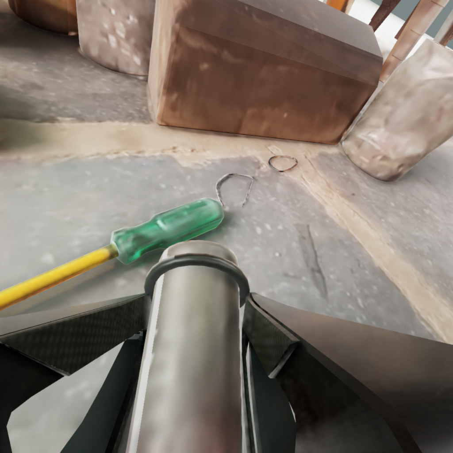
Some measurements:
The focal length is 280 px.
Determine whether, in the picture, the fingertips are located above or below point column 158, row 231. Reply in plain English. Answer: The fingertips appear below point column 158, row 231 in the picture.
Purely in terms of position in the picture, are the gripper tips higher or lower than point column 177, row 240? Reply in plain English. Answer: In the picture, the gripper tips appear lower than point column 177, row 240.
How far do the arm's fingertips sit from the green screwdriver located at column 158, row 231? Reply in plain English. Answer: 0.105m.
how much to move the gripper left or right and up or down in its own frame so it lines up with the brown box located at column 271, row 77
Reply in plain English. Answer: It's 0.056m to the right and 0.133m up.
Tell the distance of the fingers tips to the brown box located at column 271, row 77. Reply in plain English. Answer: Something like 0.279m.
